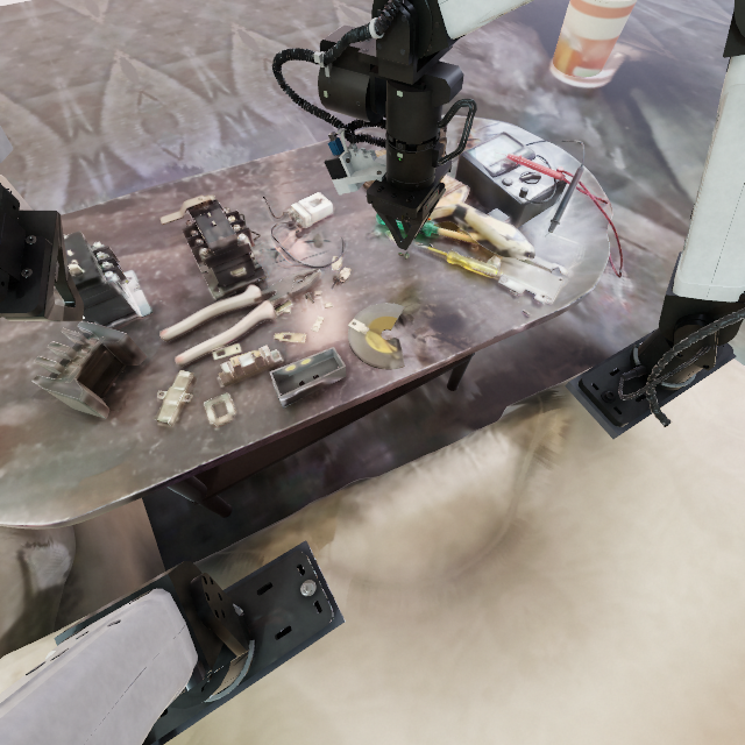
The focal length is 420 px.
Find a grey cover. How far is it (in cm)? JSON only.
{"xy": [331, 367], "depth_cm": 50.2}
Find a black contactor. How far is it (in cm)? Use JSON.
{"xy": [233, 261], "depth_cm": 52.6}
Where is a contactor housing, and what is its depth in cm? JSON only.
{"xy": [96, 377], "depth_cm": 47.4}
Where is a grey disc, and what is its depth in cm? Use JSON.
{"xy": [368, 353], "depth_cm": 51.5}
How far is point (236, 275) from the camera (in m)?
0.541
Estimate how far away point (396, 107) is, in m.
0.401
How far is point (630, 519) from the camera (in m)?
0.536
